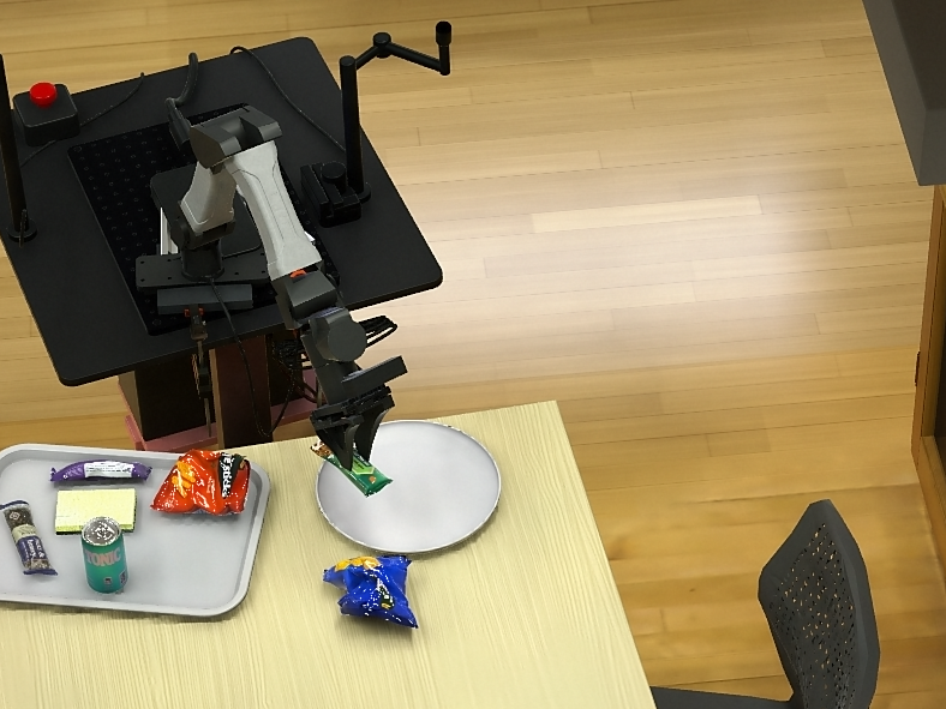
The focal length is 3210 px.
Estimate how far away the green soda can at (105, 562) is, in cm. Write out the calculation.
True size ≈ 11.1 cm
Opposite edges: (99, 517), (110, 593)
Size in the image = √((110 - 99)² + (593 - 517)²) = 77 px
Distance = focal length · true size / size in the image = 3210 · 11.1 / 77 = 462.7 cm
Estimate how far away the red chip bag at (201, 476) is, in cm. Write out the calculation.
True size ≈ 9.0 cm
Opposite edges: (197, 513), (204, 451)
Size in the image = √((204 - 197)² + (513 - 451)²) = 62 px
Distance = focal length · true size / size in the image = 3210 · 9.0 / 62 = 466.0 cm
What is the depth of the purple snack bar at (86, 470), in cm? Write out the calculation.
True size ≈ 14.5 cm
Opposite edges: (51, 470), (150, 470)
Size in the image = 150 - 51 = 99 px
Distance = focal length · true size / size in the image = 3210 · 14.5 / 99 = 470.2 cm
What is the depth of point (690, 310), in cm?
593.0
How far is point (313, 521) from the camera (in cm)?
457.4
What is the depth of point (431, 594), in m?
4.466
